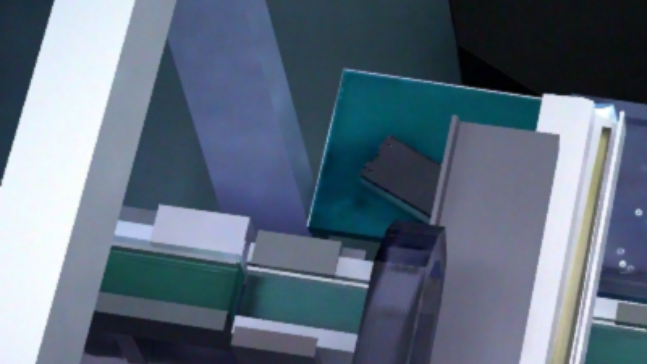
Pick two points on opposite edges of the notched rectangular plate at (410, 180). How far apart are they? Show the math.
Actual size ≈ 5.4 cm
Edges: (394, 197), (420, 152)
Size in pixels = √((420 - 394)² + (197 - 152)²) = 52 px
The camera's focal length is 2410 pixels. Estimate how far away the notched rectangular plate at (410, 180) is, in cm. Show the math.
Distance from the camera = focal length × actual size / size in pixels = 2410 × 5.4 / 52 = 250.3 cm
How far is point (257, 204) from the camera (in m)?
2.363
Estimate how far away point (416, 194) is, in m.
2.338
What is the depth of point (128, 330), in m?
2.341
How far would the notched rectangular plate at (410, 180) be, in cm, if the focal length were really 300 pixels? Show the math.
Distance from the camera = focal length × actual size / size in pixels = 300 × 5.4 / 52 = 31.2 cm
